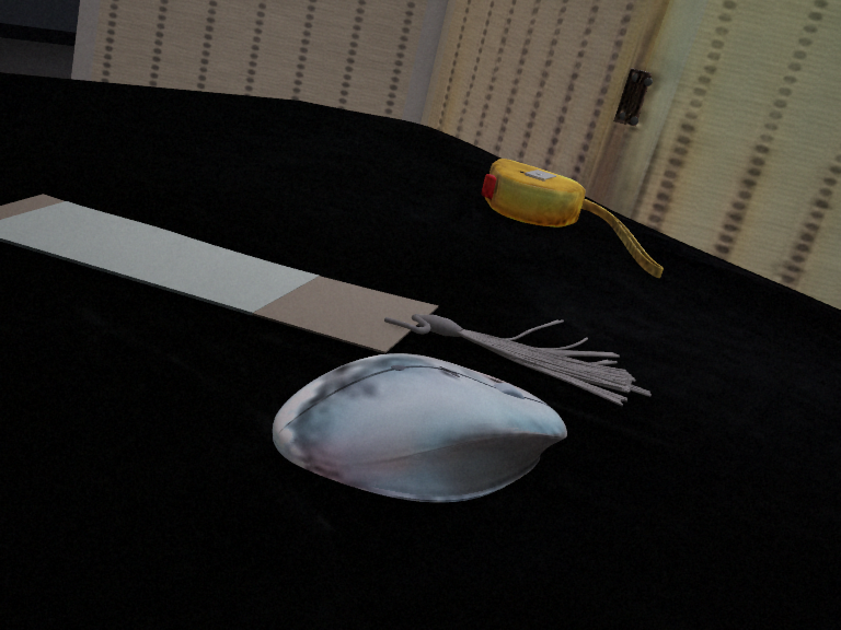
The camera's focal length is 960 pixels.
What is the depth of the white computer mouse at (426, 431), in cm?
33.4
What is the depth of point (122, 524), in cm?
26.2
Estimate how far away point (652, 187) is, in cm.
90.4
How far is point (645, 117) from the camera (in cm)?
88.3
